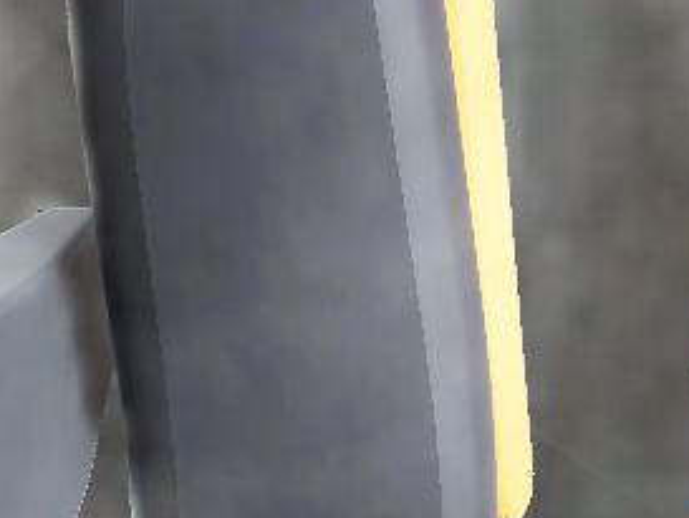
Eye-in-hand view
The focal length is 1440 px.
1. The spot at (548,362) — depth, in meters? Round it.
around 0.14 m
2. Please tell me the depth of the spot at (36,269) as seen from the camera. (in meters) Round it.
around 0.10 m
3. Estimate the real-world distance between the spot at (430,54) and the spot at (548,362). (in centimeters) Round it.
around 6 cm
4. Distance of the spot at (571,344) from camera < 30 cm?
yep
